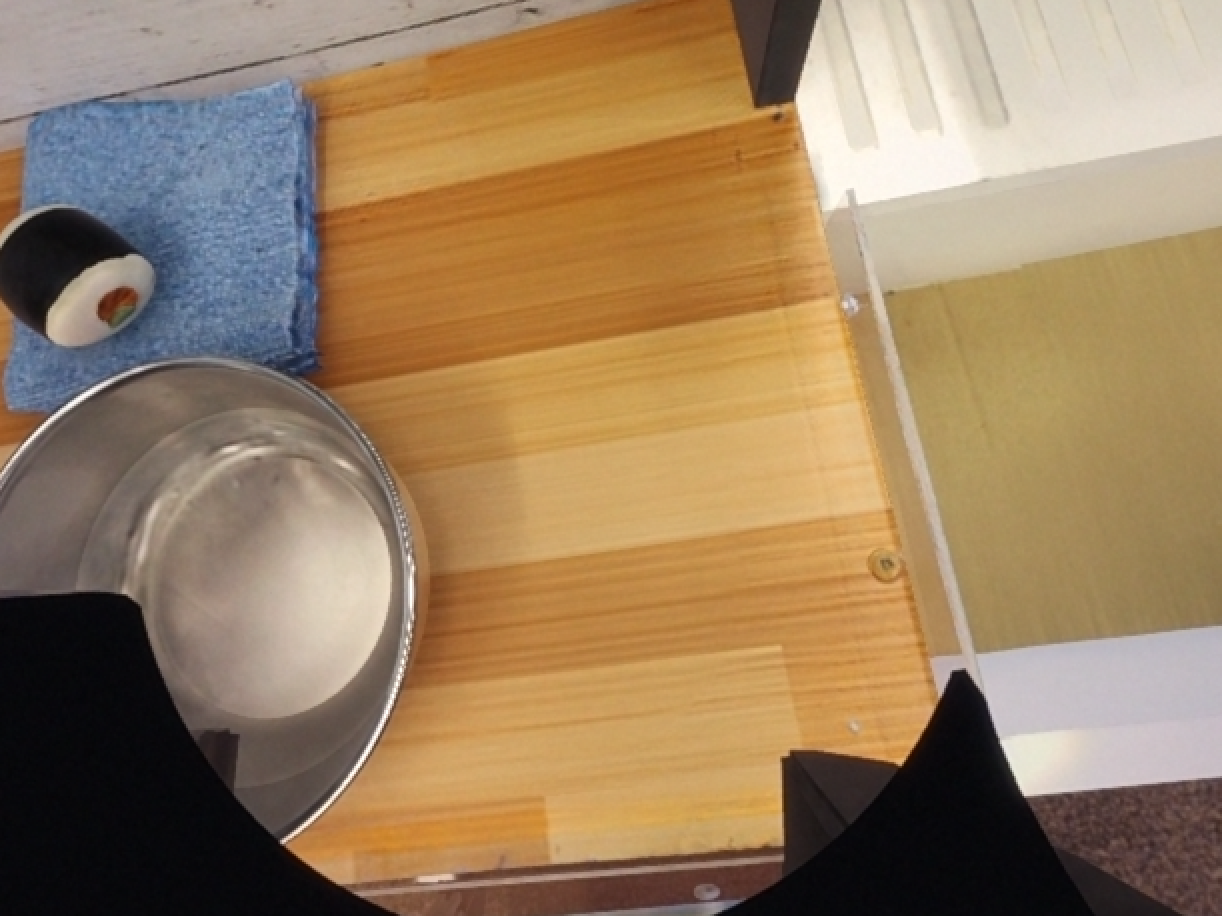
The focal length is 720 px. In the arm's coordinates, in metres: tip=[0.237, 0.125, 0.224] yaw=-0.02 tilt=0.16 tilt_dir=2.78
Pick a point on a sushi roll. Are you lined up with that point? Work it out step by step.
Sushi roll: at (69, 277)
Spot straight below the gripper: (602, 636)
Gap right in the picture ~ -0.139 m
Gap up in the picture ~ 0.095 m
Picture right, in the arm's axes = (cos(yaw), sin(yaw)) = (cos(-0.02), sin(-0.02)) = (1.000, -0.020)
Picture up, in the arm's axes = (-sin(yaw), cos(yaw)) = (0.020, 1.000)
Move = gap right * picture right + gap up * picture up = -0.139 * (1.000, -0.020) + 0.095 * (0.020, 1.000) = (-0.137, 0.098) m
New position = tip + move = (0.237, 0.125) + (-0.137, 0.098) = (0.100, 0.223) m
Distance to move = sqrt((-0.137)**2 + 0.098**2) = 0.168 m
Lined up (within 0.02 m)? 0.168 >= 0.02, so no
